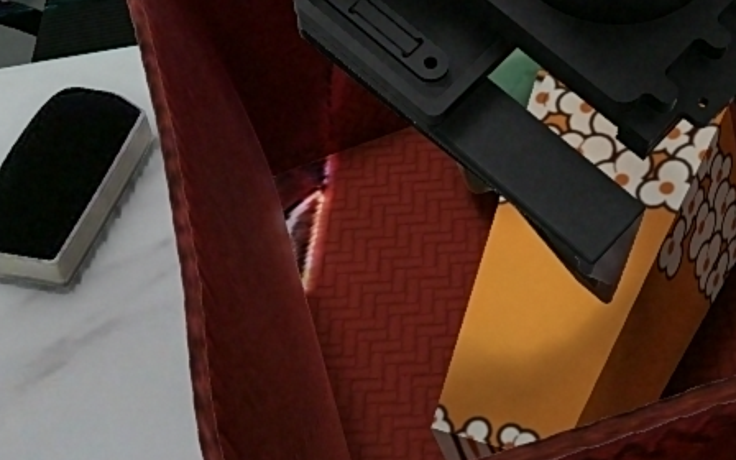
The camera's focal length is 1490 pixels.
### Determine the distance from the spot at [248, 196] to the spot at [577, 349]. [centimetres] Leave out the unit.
15.7

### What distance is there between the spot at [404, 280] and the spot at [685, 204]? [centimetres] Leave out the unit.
16.2

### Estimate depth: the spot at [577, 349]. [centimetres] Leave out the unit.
57.7

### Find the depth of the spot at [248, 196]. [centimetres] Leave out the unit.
63.6

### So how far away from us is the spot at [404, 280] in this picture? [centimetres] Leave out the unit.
71.1

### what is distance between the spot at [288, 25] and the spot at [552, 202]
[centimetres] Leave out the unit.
38.9

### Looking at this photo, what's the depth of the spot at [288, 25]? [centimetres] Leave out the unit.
72.5

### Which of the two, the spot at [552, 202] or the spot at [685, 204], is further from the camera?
spot at [685, 204]

